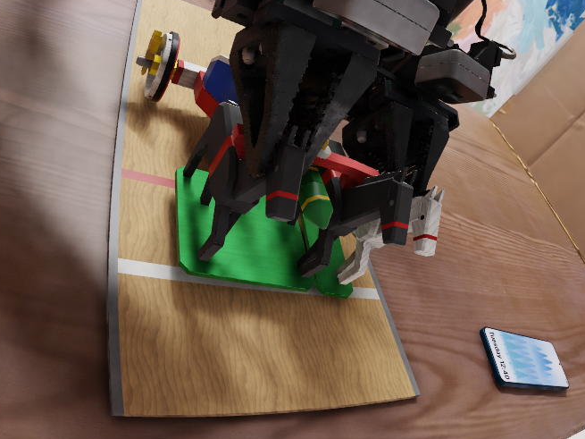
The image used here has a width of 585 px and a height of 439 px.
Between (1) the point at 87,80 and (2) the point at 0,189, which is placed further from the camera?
(1) the point at 87,80

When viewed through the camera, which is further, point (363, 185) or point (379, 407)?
point (379, 407)

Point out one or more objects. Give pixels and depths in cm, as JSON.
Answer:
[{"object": "phone", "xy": [546, 371], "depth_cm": 48.0}]

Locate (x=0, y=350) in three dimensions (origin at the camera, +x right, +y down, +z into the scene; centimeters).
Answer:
(-17.4, 7.9, 22.5)

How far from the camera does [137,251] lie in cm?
31.7

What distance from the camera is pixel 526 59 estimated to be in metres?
1.089

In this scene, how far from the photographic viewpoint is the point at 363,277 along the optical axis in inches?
16.88

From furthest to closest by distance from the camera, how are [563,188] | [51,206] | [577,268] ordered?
[563,188] → [577,268] → [51,206]

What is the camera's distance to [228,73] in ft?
1.244

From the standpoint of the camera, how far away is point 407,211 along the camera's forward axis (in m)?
0.268

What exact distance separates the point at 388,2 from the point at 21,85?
0.354m

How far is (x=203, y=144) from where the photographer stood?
330 millimetres

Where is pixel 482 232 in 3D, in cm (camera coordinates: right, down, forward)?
(28.8, 2.1, 64.9)

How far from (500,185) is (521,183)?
5.14 inches

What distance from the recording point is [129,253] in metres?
0.313

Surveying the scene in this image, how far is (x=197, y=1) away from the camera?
2.159 feet

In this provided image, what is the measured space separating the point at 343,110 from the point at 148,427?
217 mm

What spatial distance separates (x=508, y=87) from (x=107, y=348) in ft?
3.988
